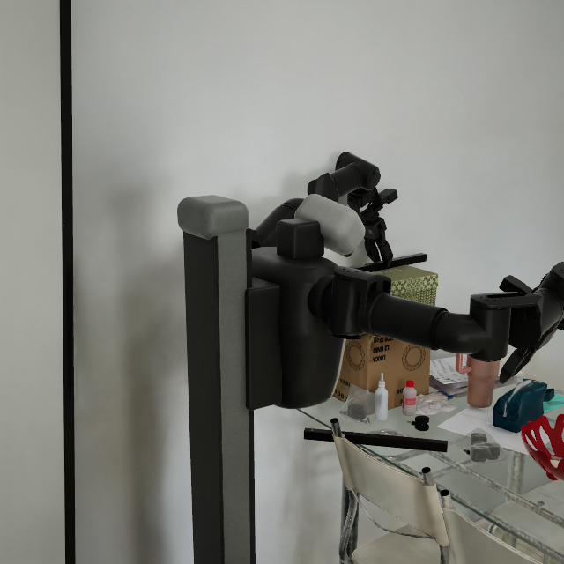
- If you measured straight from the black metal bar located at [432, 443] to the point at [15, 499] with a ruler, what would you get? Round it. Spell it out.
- four feet
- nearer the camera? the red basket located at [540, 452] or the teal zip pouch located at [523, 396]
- the red basket
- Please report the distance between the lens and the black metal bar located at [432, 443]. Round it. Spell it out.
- eight feet
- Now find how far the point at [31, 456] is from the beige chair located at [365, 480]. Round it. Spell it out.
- three feet
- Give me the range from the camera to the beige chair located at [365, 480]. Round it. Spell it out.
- seven feet
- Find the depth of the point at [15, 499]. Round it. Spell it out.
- seven feet
